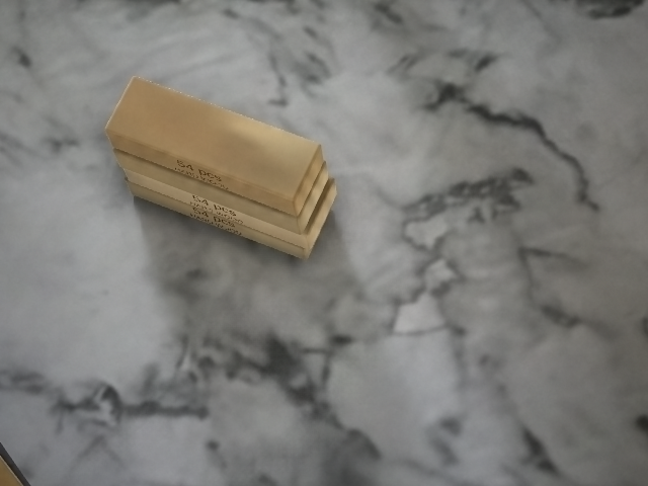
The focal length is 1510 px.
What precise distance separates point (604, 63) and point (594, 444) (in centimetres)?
15.2

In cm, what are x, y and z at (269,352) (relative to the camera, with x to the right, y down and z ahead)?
(-2.0, 4.0, 55.6)

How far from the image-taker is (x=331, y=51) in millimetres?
601

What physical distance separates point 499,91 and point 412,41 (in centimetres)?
4.1

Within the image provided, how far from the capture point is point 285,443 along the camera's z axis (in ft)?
1.78

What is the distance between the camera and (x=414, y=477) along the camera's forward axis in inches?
21.08

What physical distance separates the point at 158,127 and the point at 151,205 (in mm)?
61

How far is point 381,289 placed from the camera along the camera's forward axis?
562mm

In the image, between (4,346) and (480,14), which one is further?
(480,14)

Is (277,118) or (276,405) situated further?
(277,118)

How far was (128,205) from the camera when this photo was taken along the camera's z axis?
0.58m

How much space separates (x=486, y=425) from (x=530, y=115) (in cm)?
12.4

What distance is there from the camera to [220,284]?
56.7 centimetres

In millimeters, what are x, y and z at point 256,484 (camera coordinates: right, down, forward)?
(-24, 86, 538)

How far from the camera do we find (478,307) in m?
0.56

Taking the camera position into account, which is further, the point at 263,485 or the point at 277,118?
the point at 277,118

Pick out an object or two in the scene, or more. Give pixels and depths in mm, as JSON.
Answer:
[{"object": "wooden block", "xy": [161, 136], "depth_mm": 525}]

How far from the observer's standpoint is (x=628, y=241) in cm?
56.2
